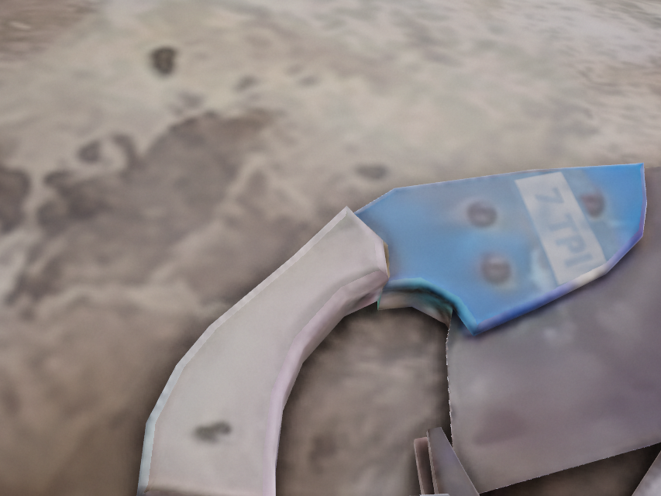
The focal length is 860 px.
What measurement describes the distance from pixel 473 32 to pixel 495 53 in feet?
0.06

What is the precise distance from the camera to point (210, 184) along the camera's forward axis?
0.916ft

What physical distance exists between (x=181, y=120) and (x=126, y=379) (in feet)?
0.31

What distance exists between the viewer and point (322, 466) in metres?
0.24

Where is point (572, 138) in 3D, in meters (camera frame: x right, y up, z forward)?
(0.088, 0.040, 0.316)

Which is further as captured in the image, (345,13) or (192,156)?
(345,13)

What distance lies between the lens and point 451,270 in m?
0.25

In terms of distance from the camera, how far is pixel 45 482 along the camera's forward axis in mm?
234

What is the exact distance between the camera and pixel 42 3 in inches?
12.88

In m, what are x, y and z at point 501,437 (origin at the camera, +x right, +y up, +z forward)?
(0.046, -0.051, 0.233)

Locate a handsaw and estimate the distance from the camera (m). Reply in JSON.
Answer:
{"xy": [578, 266], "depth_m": 0.255}

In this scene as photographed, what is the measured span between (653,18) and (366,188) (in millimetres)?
197

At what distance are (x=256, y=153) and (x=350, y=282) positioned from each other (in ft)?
0.23

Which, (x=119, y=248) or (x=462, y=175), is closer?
(x=119, y=248)

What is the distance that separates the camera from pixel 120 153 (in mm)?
281

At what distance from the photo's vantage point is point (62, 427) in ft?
0.79

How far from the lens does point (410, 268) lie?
25.1 centimetres
